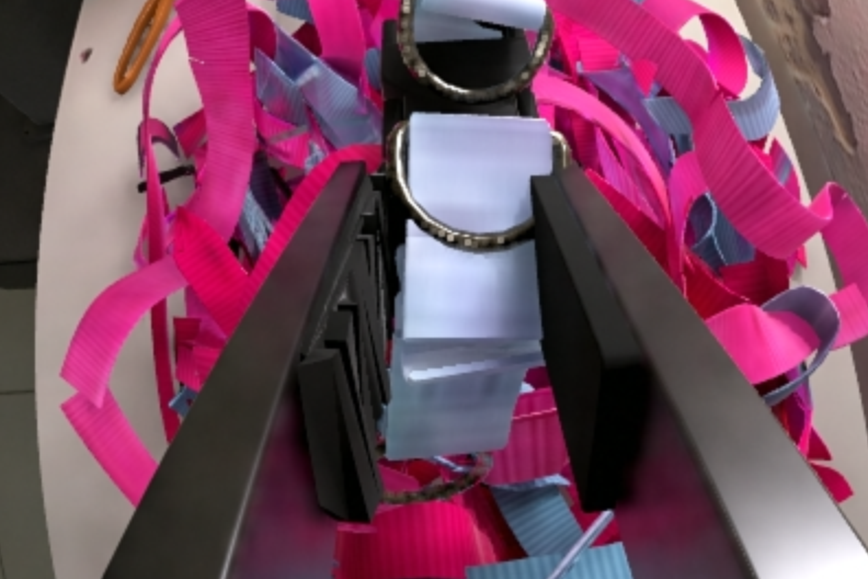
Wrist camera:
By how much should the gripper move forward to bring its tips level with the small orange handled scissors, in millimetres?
272
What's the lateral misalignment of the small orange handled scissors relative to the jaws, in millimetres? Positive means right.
-179
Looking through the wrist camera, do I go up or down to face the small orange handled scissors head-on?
up
